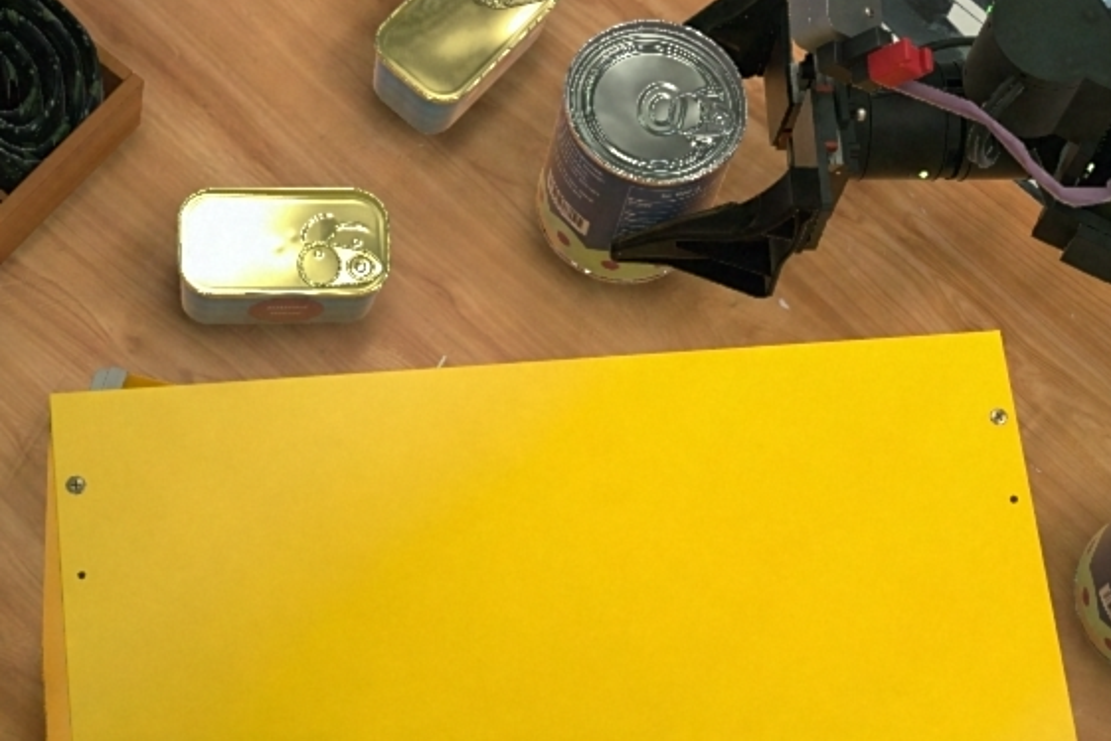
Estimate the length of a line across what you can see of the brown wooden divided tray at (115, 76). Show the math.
Physical size ~ 10.4 cm
Opposite edges: (13, 252), (125, 65)
Size in pixels = sqrt((125 - 13)**2 + (252 - 65)**2) = 218 px
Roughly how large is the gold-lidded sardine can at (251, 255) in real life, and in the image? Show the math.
Physical size ~ 9.8 cm
Opposite edges: (177, 255), (390, 255)
Size in pixels = 390 - 177 = 213 px
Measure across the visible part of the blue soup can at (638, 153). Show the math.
Physical size ~ 13.3 cm
Opposite edges: (597, 278), (681, 26)
Size in pixels = sqrt((681 - 597)**2 + (278 - 26)**2) = 266 px
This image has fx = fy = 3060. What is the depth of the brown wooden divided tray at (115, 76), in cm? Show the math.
Distance = focal length * physical size / size in pixels = 3060 * 10.4 / 218 = 146.0 cm
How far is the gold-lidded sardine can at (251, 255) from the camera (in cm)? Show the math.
Distance = focal length * physical size / size in pixels = 3060 * 9.8 / 213 = 140.8 cm
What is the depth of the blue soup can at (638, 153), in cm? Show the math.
Distance = focal length * physical size / size in pixels = 3060 * 13.3 / 266 = 153.0 cm
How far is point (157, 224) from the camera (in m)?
1.467
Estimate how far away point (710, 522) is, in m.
1.096
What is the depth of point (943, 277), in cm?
154.7
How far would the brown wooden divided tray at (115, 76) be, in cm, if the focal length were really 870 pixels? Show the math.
Distance = focal length * physical size / size in pixels = 870 * 10.4 / 218 = 41.5 cm
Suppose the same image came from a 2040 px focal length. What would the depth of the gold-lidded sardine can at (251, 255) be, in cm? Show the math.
Distance = focal length * physical size / size in pixels = 2040 * 9.8 / 213 = 93.9 cm
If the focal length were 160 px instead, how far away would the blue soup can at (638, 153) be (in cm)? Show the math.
Distance = focal length * physical size / size in pixels = 160 * 13.3 / 266 = 8.0 cm
